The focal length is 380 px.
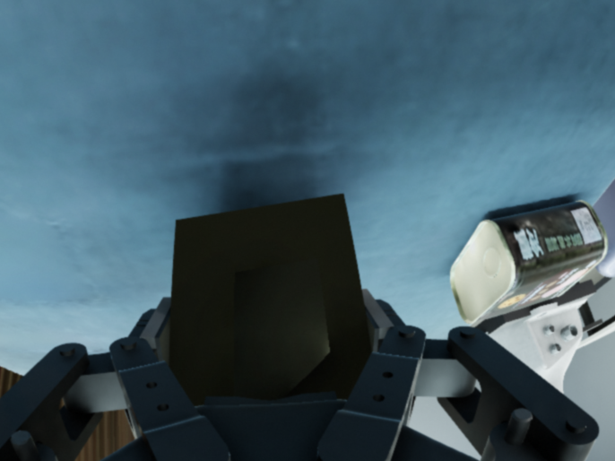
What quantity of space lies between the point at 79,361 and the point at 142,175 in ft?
0.293

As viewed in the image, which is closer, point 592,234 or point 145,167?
point 145,167

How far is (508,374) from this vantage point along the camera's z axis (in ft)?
0.276

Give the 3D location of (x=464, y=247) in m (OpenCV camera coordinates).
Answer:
(0.117, 0.014, 0.270)

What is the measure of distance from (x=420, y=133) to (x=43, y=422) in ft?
0.562

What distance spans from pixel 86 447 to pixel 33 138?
1.351m

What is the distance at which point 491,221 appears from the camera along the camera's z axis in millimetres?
233

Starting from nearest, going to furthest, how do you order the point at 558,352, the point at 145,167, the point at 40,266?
the point at 145,167 → the point at 40,266 → the point at 558,352

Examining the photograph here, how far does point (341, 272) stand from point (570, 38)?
0.140m

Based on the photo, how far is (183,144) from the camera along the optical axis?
143 millimetres

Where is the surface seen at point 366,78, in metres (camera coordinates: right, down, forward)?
(0.022, -0.055, 0.132)

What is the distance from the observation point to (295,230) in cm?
14.0

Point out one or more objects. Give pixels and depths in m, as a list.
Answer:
- black food can (486, 282): 0.249 m

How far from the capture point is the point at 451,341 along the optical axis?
0.105 meters

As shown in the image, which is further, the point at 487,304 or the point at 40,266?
the point at 487,304

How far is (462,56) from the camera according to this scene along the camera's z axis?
12.8 cm

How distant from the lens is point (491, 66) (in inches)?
5.28

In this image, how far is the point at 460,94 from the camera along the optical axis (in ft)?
0.476
